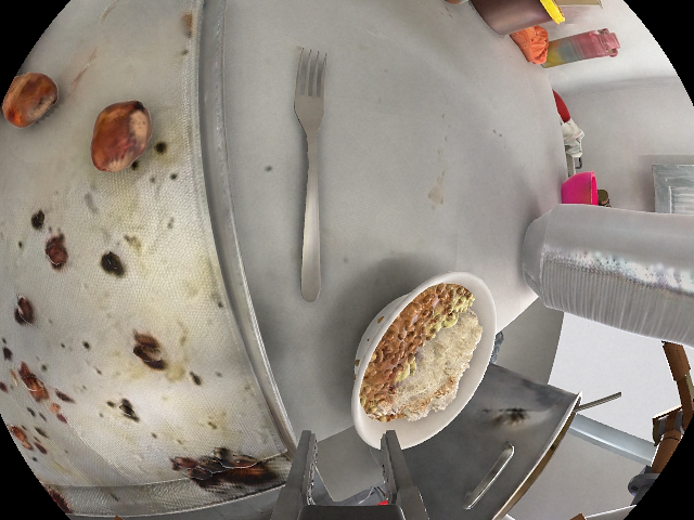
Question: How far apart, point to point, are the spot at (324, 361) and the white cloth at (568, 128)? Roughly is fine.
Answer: 1.14 meters

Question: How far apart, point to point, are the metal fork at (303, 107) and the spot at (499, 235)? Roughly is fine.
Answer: 0.29 meters

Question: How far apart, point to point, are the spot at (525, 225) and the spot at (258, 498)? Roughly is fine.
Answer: 1.63 meters

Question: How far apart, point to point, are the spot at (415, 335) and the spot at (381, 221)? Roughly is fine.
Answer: 0.10 meters

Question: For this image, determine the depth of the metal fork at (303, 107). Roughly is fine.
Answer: 0.17 meters

